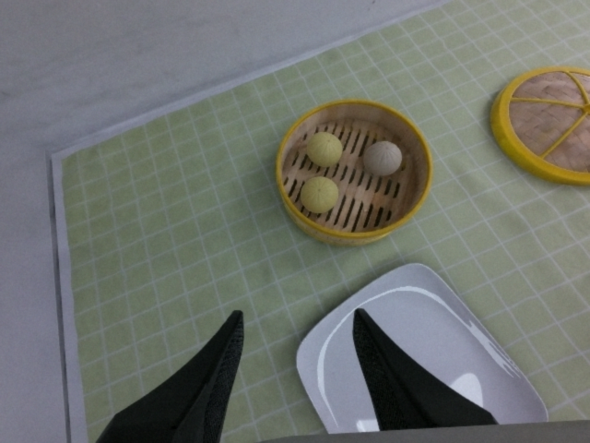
The distance between the lens and the bamboo steamer basket at column 417, row 174 is 0.326 m.
From where the picture was taken, the yellow steamed bun at column 318, row 197 is about 0.294 m away.
From the viewpoint of this photo, the surface at column 466, row 291 is 0.304 m away.
Between the surface at column 398, row 116 and the surface at column 442, row 123, the one that lies farther from the camera is the surface at column 442, row 123.
The nearer to the camera, of the surface at column 88, row 253 and the surface at column 373, row 293, is the surface at column 373, row 293.
The estimated depth of the surface at column 209, row 420 from the camera is 0.081 m.
The surface at column 561, row 159 appears at a camera distance of 0.320 m.
The segment joining the yellow steamed bun at column 318, row 197 and the bamboo steamer basket at column 417, row 174 has a length of 0.163 m.
